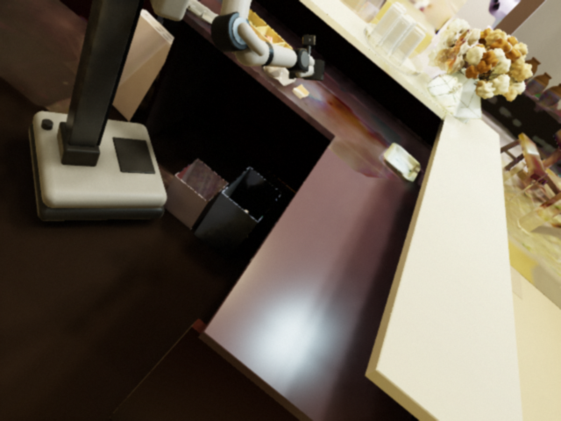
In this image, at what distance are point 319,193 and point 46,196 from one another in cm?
99.5

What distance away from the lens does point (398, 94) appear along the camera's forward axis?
199.0 centimetres

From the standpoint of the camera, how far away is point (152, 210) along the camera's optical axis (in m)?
1.744

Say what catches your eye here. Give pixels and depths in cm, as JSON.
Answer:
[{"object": "black bin", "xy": [242, 195], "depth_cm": 202.7}, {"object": "drinking glass", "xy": [394, 36], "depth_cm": 165.4}, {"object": "clear tray", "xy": [415, 67], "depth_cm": 185.8}]

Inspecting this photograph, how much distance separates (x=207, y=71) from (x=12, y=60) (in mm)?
962

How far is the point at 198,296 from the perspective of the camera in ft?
5.695

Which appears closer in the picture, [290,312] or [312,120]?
[290,312]

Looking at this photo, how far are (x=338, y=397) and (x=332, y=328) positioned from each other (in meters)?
0.161

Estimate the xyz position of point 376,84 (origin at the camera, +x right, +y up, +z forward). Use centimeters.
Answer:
(48.5, 63.6, 200.5)

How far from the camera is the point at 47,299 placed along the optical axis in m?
1.416

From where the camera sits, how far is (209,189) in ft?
6.574

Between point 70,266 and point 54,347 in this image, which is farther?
point 70,266

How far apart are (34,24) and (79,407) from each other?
2061mm

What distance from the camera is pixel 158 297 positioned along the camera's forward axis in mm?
1635

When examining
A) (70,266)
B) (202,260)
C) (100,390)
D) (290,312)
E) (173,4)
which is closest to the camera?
(290,312)

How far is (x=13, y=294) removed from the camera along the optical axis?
1370mm

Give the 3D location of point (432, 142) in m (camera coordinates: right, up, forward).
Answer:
(0.787, 0.351, 2.052)

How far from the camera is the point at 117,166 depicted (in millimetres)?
1673
